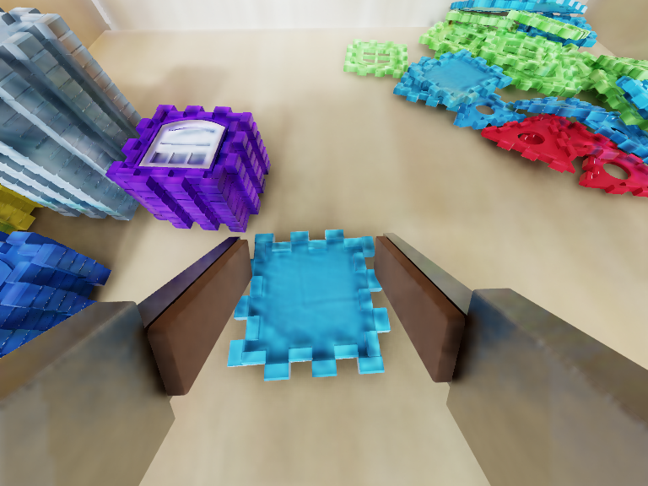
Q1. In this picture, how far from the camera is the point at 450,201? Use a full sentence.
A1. Seen from the camera, the point at 450,201 lies at a depth of 12.5 centimetres.

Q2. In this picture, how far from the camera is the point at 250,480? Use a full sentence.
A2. Seen from the camera, the point at 250,480 lies at a depth of 7.3 centimetres.

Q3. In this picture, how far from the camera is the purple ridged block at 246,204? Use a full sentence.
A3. Seen from the camera, the purple ridged block at 246,204 lies at a depth of 11.4 centimetres.

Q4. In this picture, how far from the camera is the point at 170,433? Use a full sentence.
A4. Seen from the camera, the point at 170,433 lies at a depth of 7.8 centimetres.

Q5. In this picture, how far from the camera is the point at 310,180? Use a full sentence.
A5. Seen from the camera, the point at 310,180 lies at a depth of 13.2 centimetres.

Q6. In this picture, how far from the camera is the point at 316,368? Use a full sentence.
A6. Seen from the camera, the point at 316,368 lies at a depth of 6.8 centimetres.

